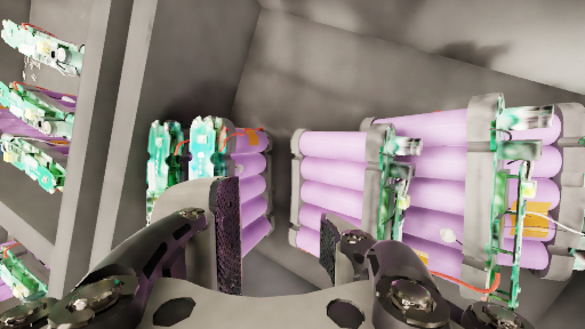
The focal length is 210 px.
Question: quick q: the surface at (573, 91) under 7.2 cm from the cam?
Answer: no

Question: Taking depth into account, what's the distance between the surface at (323, 261) and the surface at (521, 273) in centimetres? Roughly is fine.
Answer: 18

Question: From this vantage point, how far off is the surface at (318, 274) in centimetres? Roughly is fine.
Answer: 22

